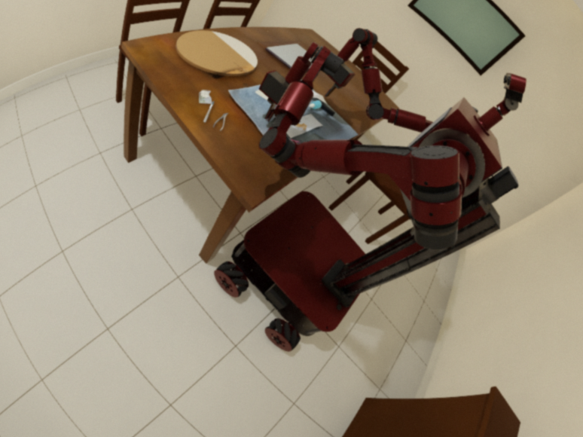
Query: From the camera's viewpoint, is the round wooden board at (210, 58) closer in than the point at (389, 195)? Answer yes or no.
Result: yes
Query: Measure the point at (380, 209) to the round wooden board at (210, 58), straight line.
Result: 69.9 in
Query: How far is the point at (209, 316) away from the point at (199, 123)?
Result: 35.6 in
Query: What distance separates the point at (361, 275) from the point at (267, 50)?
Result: 47.2 in
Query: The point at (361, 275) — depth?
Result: 43.3 in
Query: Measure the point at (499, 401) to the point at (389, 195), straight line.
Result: 52.4 in
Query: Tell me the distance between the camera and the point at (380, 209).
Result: 88.1 in
